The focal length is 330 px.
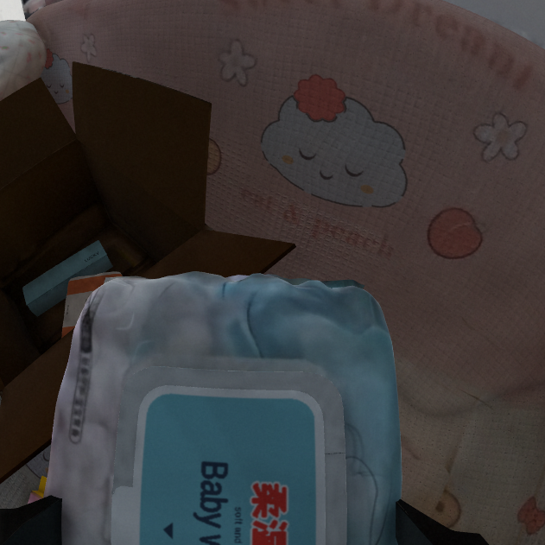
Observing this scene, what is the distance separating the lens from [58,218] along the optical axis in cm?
44.2

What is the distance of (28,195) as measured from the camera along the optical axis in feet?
1.226

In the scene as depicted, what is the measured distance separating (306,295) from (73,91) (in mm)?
439

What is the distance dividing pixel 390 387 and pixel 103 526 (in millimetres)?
95

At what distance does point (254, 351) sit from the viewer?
9.4 centimetres

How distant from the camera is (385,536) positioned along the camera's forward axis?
0.224 feet

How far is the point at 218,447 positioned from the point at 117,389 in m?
0.034

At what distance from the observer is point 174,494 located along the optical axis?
0.069 meters

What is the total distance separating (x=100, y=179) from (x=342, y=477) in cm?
49.5

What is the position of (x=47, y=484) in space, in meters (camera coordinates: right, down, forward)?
(-0.067, 0.065, 0.067)

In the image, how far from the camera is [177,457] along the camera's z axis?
7.4 cm

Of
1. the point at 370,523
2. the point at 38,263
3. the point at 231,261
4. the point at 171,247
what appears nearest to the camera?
the point at 370,523

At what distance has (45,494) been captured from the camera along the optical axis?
0.211 ft

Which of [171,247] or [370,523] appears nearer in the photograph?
[370,523]

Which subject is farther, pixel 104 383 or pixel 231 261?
pixel 231 261

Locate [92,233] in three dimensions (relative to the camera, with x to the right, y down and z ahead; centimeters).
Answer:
(-32.2, -6.9, 52.1)

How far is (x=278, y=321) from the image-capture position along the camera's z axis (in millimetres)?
94
